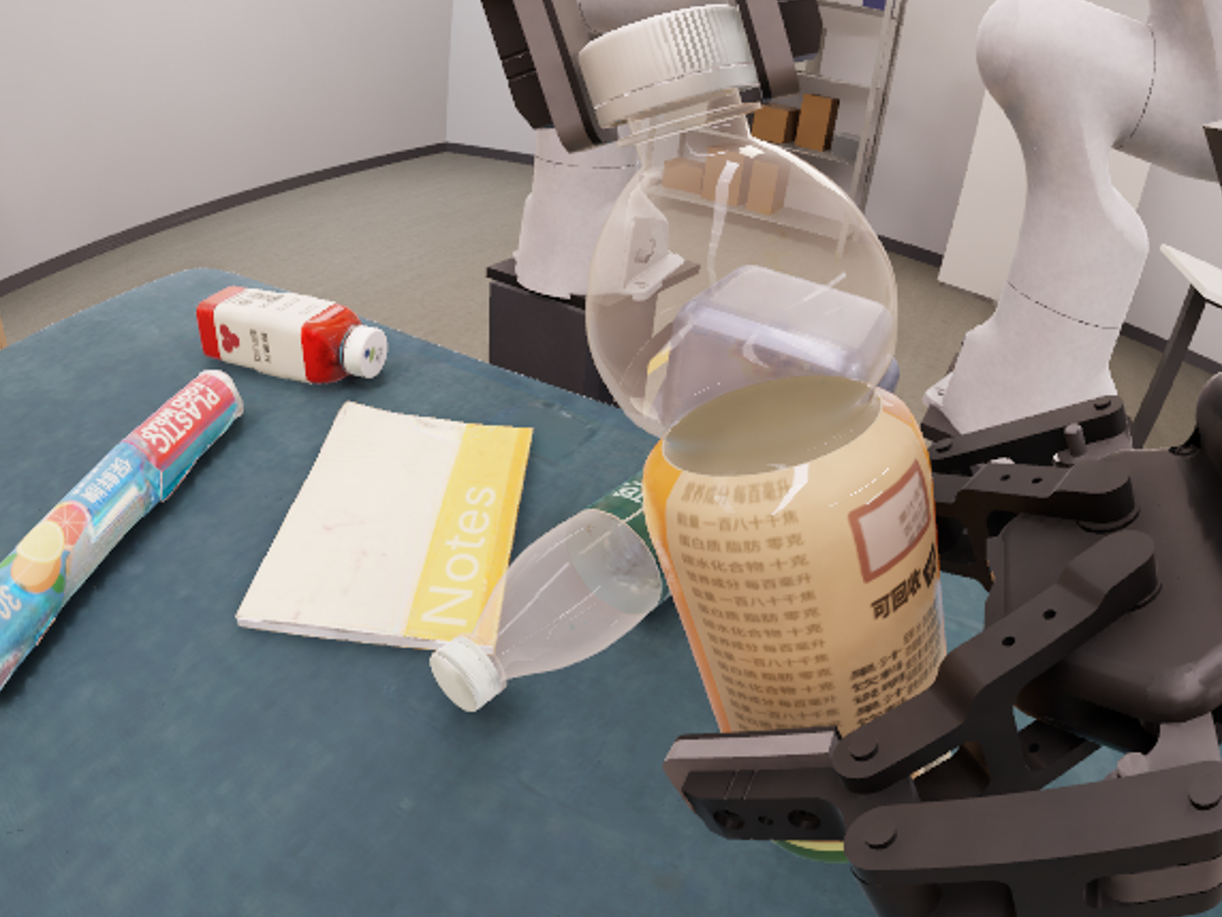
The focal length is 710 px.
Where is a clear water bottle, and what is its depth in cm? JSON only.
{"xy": [609, 548], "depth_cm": 33.7}
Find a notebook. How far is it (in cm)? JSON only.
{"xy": [366, 516], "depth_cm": 41.1}
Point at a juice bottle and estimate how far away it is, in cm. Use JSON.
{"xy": [697, 242], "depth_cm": 10.6}
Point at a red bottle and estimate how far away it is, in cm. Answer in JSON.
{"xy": [248, 330], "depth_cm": 52.5}
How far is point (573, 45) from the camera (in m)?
0.11
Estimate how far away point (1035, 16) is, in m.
0.39
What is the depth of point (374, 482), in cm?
44.0
